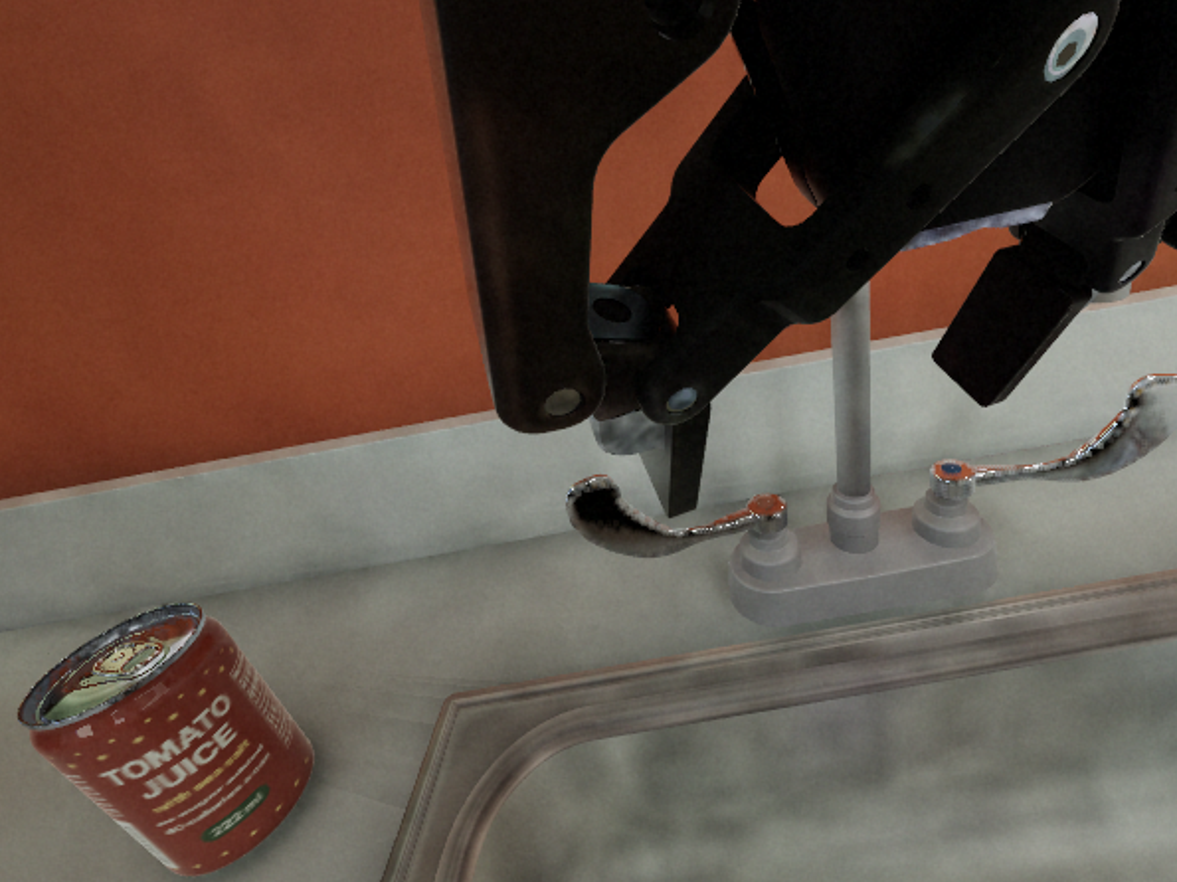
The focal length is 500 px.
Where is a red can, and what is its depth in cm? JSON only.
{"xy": [206, 738], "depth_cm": 19.9}
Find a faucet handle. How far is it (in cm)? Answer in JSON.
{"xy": [632, 527], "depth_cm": 25.3}
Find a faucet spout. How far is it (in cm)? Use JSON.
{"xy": [855, 457], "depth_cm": 26.2}
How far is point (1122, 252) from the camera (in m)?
0.09
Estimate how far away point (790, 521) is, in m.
0.35
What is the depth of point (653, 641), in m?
0.28
